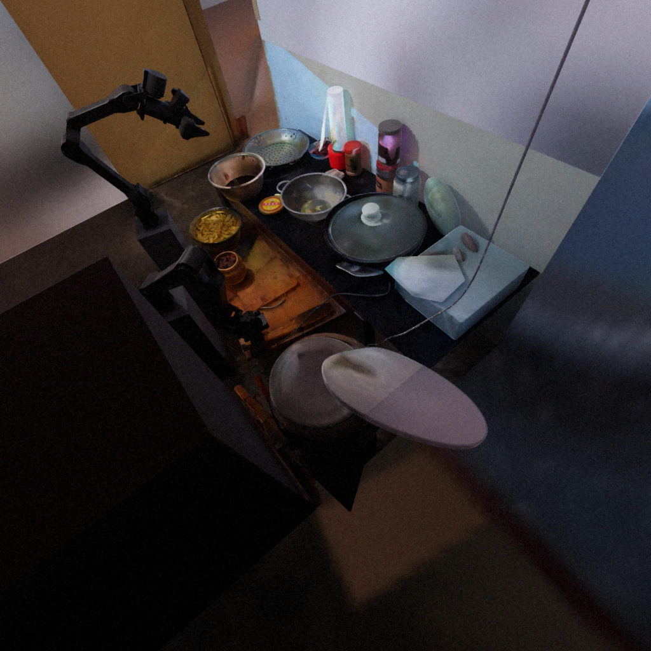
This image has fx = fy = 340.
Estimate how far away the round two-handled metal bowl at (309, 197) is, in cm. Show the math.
Actual size ≈ 24.7 cm
Edge pixels: (284, 206), (346, 186)
Size in pixels = √((346 − 284)² + (206 − 186)²) = 65 px
Depth = focal length × actual size ÷ size in pixels = 340 × 24.7 ÷ 65 = 129.2 cm
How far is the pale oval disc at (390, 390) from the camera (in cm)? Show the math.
Actual size ≈ 41.6 cm
Edge pixels: (326, 358), (484, 438)
Size in pixels = √((484 − 326)² + (438 − 358)²) = 177 px
Depth = focal length × actual size ÷ size in pixels = 340 × 41.6 ÷ 177 = 79.9 cm
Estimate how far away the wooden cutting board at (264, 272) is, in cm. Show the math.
Actual size ≈ 24.8 cm
Edge pixels: (238, 295), (280, 260)
Size in pixels = √((280 − 238)² + (295 − 260)²) = 55 px
Depth = focal length × actual size ÷ size in pixels = 340 × 24.8 ÷ 55 = 153.3 cm
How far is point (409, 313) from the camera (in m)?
1.053
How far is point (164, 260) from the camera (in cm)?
152.2
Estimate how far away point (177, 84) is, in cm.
211.0
